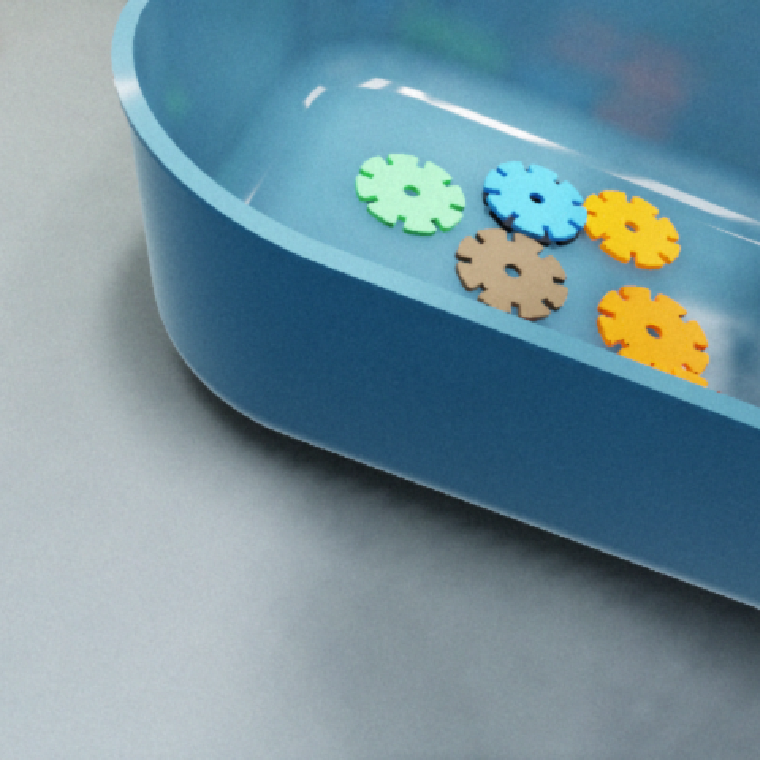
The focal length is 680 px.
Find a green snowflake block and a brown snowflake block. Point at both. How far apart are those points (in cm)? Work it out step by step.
Green snowflake block: at (391, 205), depth ≈ 18.7 cm
Brown snowflake block: at (493, 273), depth ≈ 18.1 cm
Offset across the image ≈ 3.3 cm
Depth offset = 18.7 − 18.1 = 0.6 cm
Straight-line distance = √(offset across the image² + depth offset²) = √(3.3² + 0.6²) = 3.4 cm
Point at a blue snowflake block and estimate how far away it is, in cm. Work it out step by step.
Location: (556, 209)
Edges: (486, 176), (583, 225)
Apparent size = √((583 − 486)² + (225 − 176)²) = 109 px
Actual size ≈ 3.2 cm
Distance = focal length × actual size / apparent size = 680 × 3.2 / 109 = 20.0 cm
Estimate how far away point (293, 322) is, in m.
0.101
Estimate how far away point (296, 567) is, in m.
0.129
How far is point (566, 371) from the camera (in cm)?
9.2
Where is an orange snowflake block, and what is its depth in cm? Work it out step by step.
Location: (673, 334)
Edges: (597, 309), (705, 347)
Apparent size = √((705 − 597)² + (347 − 309)²) = 114 px
Actual size ≈ 3.1 cm
Distance = focal length × actual size / apparent size = 680 × 3.1 / 114 = 18.5 cm
